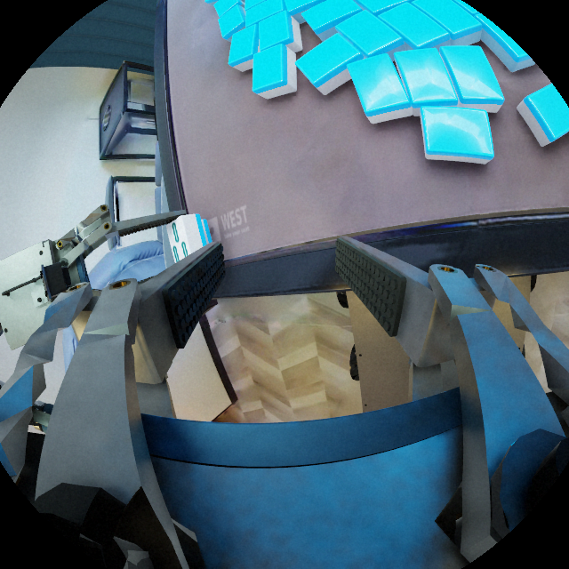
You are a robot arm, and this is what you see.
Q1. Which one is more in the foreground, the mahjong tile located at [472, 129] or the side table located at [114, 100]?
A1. The mahjong tile sits closer.

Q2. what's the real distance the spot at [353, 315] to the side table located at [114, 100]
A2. That's roughly 1.626 m.

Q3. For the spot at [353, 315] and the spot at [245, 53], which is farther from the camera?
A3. The spot at [353, 315] is further.

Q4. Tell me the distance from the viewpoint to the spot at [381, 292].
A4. I'd say 0.072 m.

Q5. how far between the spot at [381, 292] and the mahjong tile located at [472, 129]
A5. I'd say 0.140 m.

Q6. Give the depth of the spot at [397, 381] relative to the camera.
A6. I'd estimate 0.647 m.

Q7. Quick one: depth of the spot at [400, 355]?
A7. Roughly 0.620 m from the viewpoint.

